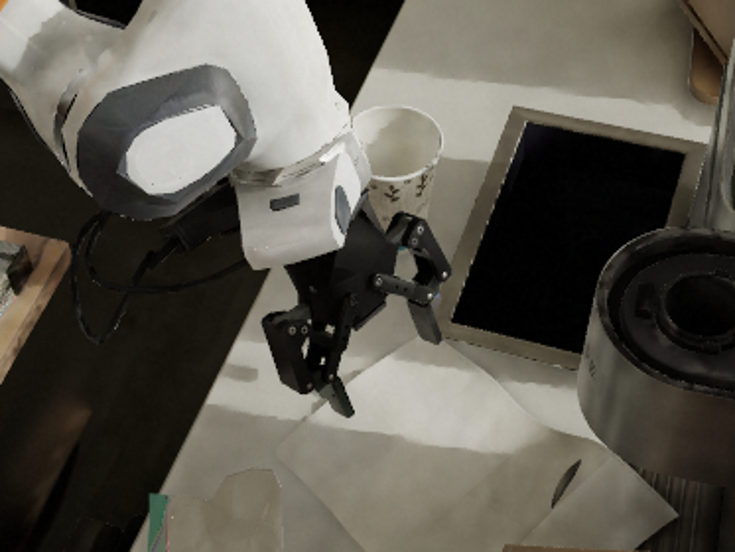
What is the distance between point column 454, row 168 and point column 99, row 418, measured point to point? In feet, please.
Close to 3.5 feet.
What is the distance between point column 166, row 58 and point column 369, row 424, measured point to point? In feet, please.
Close to 1.3 feet.
What is the distance between point column 521, row 521 and point column 34, row 483, measured point to point? In feet, please.
Close to 4.1 feet.
Estimate depth: point column 24, row 416. In feet, please.
About 6.8 feet from the camera.
which is nearer, point column 99, row 418 or point column 521, row 521
Pretty sure it's point column 521, row 521.
How far away does point column 454, row 168 sit from the point where this was shot? In feet, please.
Depth: 4.0 feet.
What is the distance between the camera and point column 166, row 58? In feet, please.
Close to 2.4 feet.
How far away does point column 34, row 483 sit from the point where this was shot? In feet, please.
About 6.6 feet from the camera.
